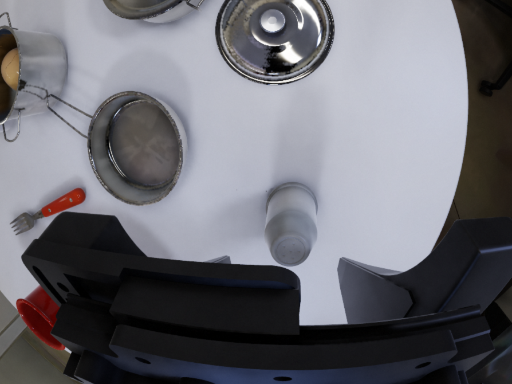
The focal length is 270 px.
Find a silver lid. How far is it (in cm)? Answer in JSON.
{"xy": [275, 17], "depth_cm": 16.9}
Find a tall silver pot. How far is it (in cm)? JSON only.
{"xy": [40, 58], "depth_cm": 16.4}
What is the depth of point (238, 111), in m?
0.215
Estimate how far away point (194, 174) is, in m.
0.234
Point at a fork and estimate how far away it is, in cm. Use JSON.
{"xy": [62, 203], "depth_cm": 24.0}
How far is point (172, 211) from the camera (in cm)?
24.8
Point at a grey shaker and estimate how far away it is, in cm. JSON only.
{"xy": [286, 243], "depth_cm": 16.8}
